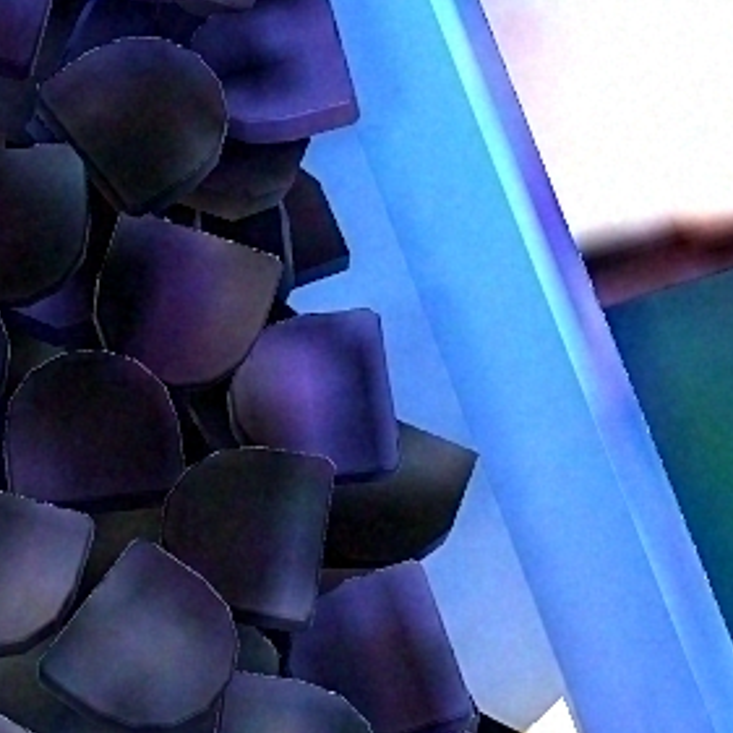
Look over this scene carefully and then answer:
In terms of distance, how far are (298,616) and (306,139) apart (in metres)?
0.06

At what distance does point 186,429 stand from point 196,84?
0.122ft

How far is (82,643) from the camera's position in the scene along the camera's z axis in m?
0.55

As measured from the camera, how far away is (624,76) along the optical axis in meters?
0.62

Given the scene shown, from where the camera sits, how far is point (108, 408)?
563mm

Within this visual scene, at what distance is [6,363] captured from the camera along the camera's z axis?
1.857 feet

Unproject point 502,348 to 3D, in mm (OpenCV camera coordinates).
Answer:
(15, -2, 575)

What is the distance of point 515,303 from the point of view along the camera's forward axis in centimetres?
56.7

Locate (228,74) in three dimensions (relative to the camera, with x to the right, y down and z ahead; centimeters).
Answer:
(-1.5, -3.2, 57.9)

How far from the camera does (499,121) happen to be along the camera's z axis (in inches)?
22.16

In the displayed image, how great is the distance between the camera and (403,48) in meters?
0.58

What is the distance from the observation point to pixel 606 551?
55.9 centimetres

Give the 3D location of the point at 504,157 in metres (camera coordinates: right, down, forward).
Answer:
(0.015, -0.022, 0.561)

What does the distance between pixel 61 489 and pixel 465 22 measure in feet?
0.22

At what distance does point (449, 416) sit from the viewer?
595mm
